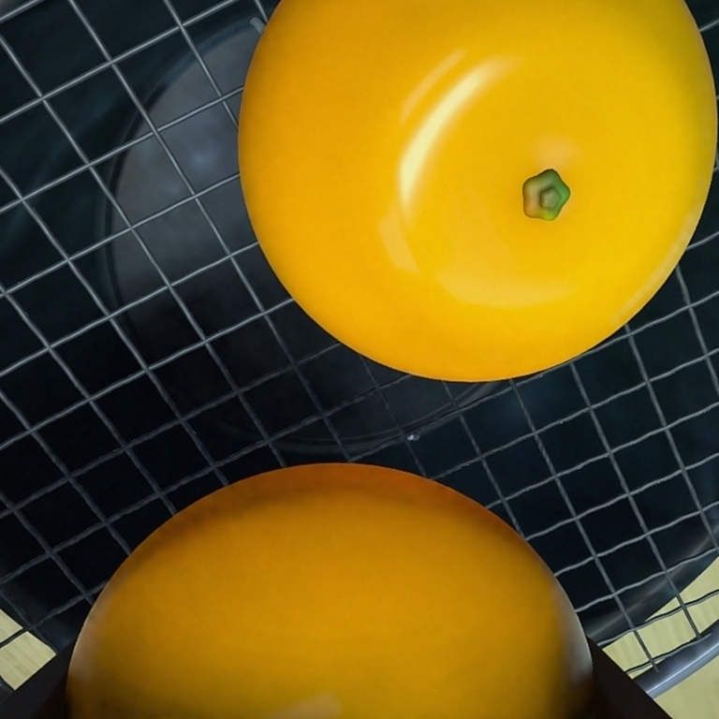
Query: Work out how far the gripper fingertips are from the round wire grill located at (x=672, y=675). Report lengths in centimetres. Return JSON.
Result: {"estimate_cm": 14.1}
